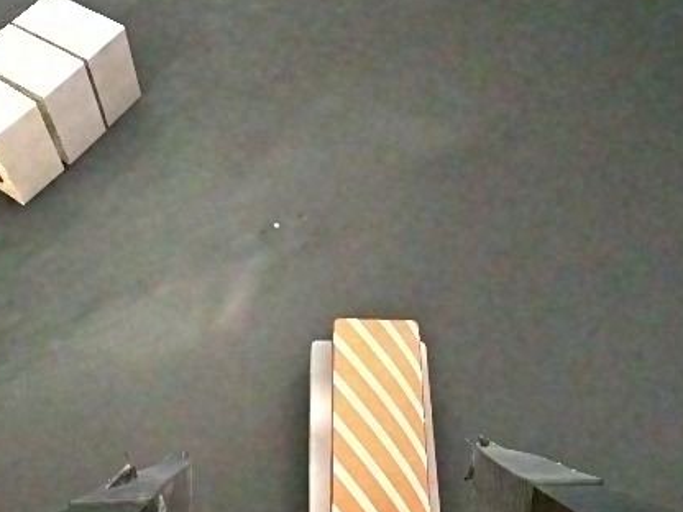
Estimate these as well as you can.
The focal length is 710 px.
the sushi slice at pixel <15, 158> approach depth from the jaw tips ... 12.6cm
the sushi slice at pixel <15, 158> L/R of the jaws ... left
